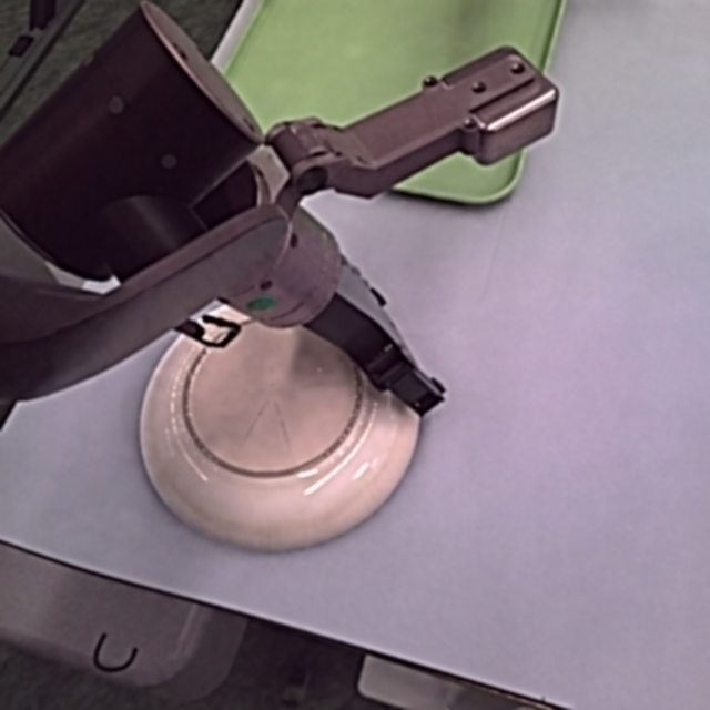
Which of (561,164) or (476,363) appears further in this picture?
(561,164)

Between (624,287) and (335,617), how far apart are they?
0.963 feet

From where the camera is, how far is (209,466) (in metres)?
0.432

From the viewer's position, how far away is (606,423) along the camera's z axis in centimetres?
46.4

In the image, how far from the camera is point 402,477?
0.454 metres

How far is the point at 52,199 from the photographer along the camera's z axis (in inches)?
9.19

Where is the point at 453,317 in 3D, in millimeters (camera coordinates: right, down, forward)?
(68, -26, 507)

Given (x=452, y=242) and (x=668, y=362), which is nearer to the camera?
(x=668, y=362)

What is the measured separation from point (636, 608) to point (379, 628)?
5.63 inches

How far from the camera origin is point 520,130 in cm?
32.4

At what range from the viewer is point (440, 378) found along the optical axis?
485 millimetres

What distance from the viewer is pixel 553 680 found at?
1.294 ft

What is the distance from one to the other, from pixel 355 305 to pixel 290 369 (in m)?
0.102

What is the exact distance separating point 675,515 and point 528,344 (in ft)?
0.454

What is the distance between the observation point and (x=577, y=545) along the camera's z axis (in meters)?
0.429

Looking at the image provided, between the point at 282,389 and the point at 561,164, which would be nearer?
the point at 282,389

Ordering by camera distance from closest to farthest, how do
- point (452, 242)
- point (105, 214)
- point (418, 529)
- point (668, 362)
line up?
point (105, 214), point (418, 529), point (668, 362), point (452, 242)

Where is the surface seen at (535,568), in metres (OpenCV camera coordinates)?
(0.104, 0.123, 0.423)

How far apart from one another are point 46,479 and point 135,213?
0.943ft

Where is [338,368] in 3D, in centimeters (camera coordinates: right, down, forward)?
(-1.0, 0.9, 45.8)

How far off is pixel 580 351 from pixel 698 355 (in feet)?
0.248

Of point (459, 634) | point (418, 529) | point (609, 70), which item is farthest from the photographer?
point (609, 70)

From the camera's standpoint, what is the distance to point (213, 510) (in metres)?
0.427
